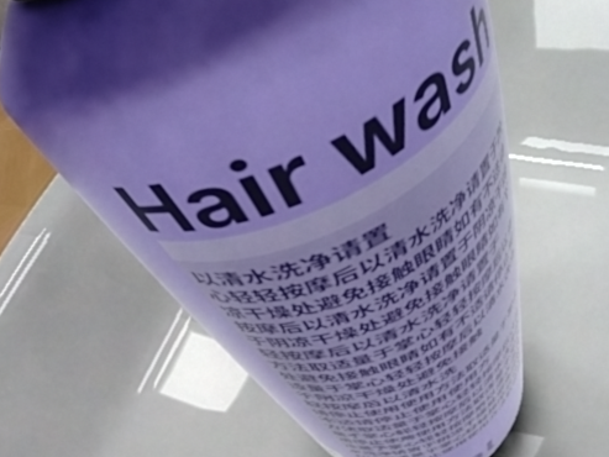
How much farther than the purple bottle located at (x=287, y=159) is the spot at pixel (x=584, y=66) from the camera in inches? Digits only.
4
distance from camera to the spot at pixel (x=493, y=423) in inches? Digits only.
3
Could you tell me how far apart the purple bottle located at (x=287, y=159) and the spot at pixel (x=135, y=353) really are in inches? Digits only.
5
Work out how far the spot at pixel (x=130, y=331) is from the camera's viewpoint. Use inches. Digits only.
5
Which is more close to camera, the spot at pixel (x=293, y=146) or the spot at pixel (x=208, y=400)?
spot at pixel (x=293, y=146)
